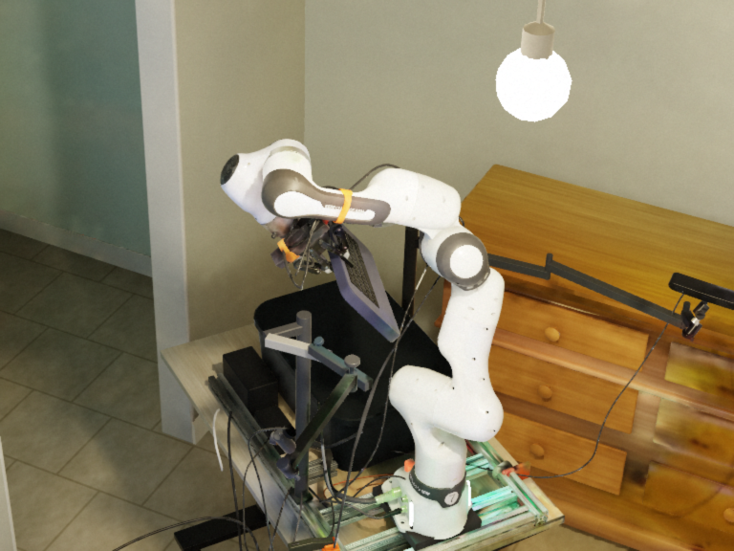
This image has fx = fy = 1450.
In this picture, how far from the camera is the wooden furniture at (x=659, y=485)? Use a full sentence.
The wooden furniture at (x=659, y=485) lies at roughly 4.09 m from the camera.
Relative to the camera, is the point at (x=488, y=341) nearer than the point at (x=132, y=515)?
yes
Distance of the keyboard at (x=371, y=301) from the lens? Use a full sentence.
The depth at the keyboard at (x=371, y=301) is 2.98 m.
